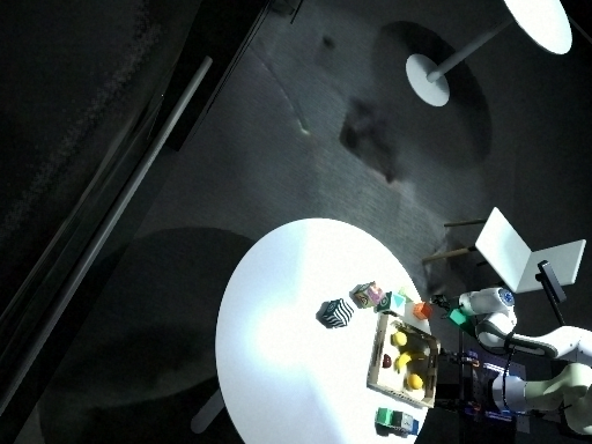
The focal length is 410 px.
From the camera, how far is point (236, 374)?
4.458ft

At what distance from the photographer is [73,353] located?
5.827 ft

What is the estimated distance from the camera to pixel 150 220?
2117 millimetres

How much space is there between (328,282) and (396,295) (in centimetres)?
28.9

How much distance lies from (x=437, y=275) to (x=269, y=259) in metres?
1.90

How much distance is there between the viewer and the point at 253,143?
8.476 ft

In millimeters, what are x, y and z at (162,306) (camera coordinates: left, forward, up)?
(652, 2016, -415)

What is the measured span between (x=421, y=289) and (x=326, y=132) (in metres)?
1.30

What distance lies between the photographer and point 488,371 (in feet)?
6.20

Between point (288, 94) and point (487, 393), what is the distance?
2139mm

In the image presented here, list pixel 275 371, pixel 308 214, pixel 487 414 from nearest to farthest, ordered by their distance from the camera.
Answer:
pixel 275 371 < pixel 487 414 < pixel 308 214

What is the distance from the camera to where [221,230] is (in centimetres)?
229.5

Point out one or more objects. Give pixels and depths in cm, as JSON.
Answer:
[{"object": "wooden tray", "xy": [386, 330], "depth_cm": 165.6}, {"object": "striped block", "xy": [335, 317], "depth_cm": 152.7}, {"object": "yellow banana", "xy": [409, 354], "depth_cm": 169.0}]

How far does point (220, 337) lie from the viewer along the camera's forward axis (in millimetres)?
1369

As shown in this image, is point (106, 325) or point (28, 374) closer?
point (28, 374)

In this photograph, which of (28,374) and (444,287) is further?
(444,287)

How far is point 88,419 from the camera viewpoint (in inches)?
68.17

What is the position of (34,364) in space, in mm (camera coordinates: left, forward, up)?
(1074, 1694, -586)
